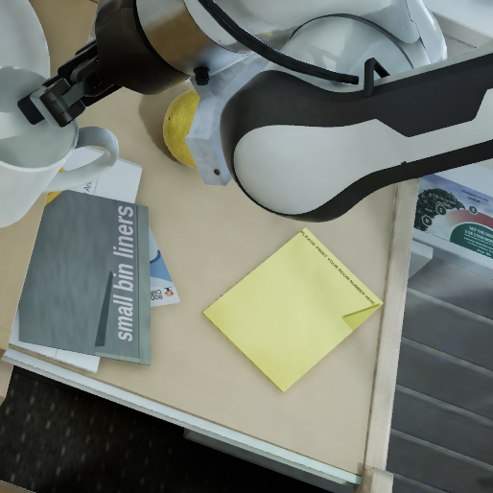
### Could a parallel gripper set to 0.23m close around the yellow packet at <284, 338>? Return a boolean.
true

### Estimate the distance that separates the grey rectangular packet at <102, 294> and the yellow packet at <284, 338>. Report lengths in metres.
0.16m

